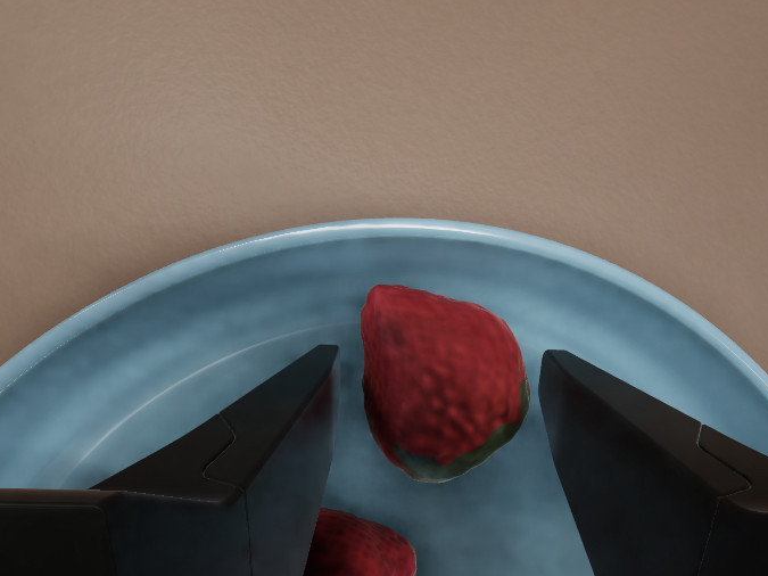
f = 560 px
What width must the gripper clear to close on the red strawberry at pixel [451, 376]?
[1] 3 cm [2] 5 cm
[1] 3 cm
